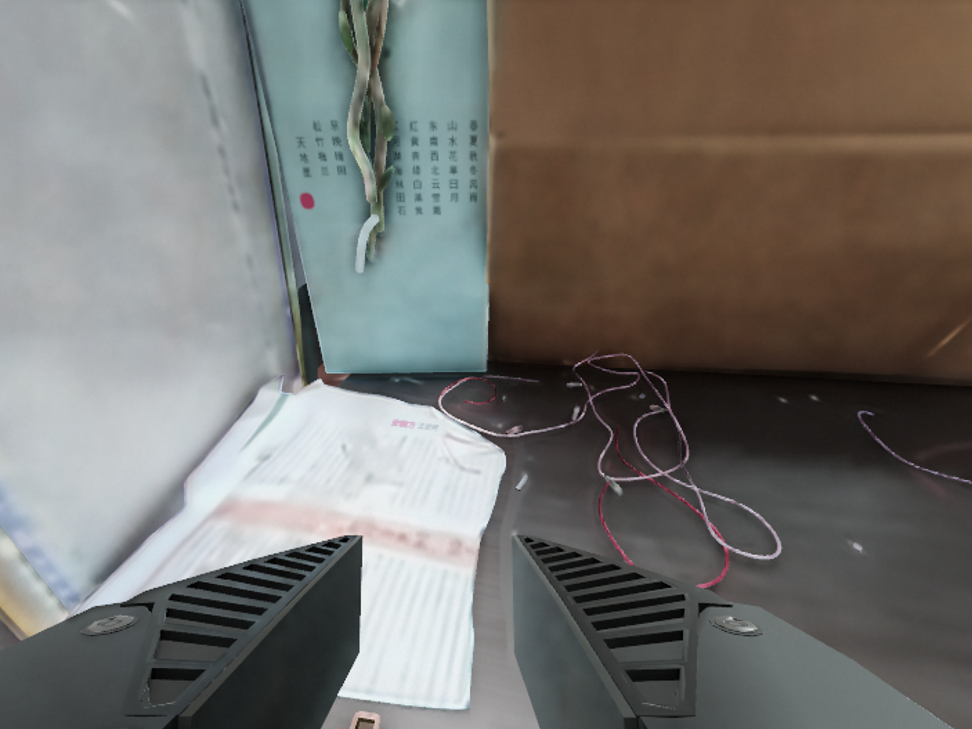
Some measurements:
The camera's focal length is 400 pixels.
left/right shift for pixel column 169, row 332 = 0.139 metres to the left
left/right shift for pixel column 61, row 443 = 0.145 metres to the left
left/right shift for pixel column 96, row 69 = 0.132 metres to the left
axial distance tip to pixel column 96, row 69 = 0.031 metres
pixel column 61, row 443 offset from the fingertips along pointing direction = 0.049 metres
